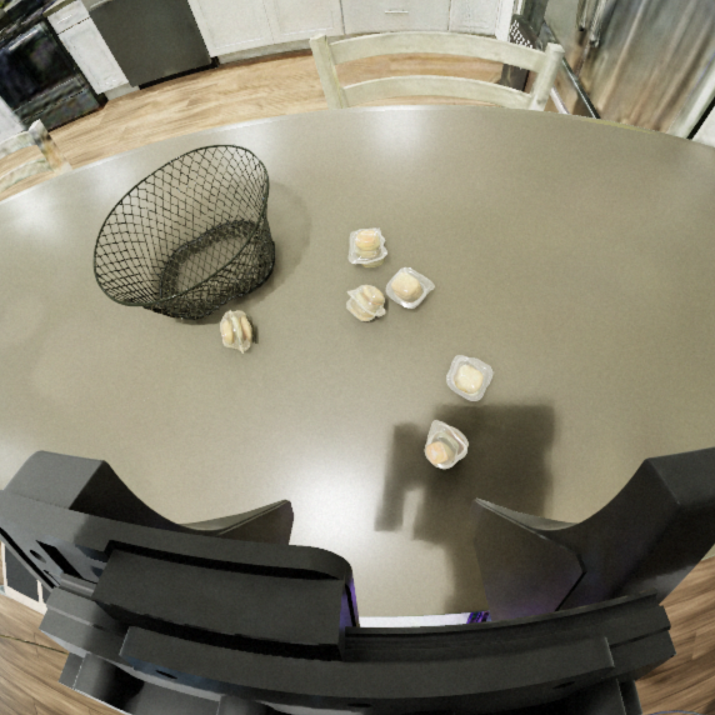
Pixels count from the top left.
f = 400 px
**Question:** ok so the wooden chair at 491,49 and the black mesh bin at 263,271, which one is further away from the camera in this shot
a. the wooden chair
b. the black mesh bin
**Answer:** a.

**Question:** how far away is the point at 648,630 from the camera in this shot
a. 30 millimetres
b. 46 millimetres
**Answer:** a.

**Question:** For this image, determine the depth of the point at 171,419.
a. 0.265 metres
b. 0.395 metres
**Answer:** b.

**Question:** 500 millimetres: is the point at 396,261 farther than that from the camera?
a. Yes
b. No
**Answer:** b.

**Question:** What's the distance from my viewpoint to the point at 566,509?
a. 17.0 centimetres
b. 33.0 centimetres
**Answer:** b.

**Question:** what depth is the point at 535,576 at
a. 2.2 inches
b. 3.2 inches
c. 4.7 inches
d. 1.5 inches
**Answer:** b.

